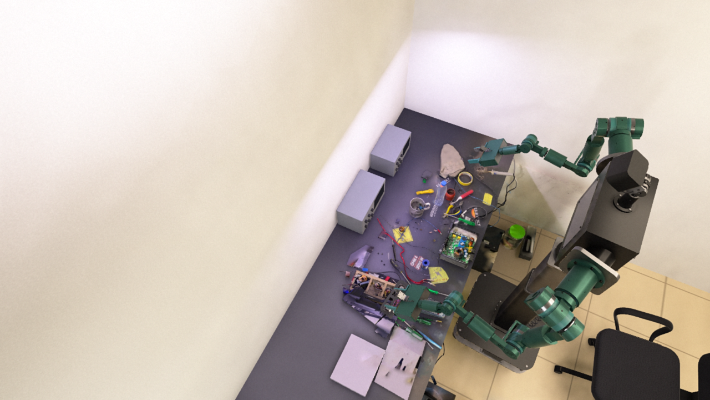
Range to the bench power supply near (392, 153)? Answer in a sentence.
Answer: The camera is 256 cm from the bench power supply near (392, 153).
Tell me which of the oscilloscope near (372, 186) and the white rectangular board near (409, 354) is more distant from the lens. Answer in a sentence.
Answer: I'd go with the oscilloscope.
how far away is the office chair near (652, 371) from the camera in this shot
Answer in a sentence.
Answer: The office chair near (652, 371) sits about 237 cm away.
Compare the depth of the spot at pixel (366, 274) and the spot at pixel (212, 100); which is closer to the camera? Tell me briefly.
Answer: Should be the spot at pixel (212, 100).
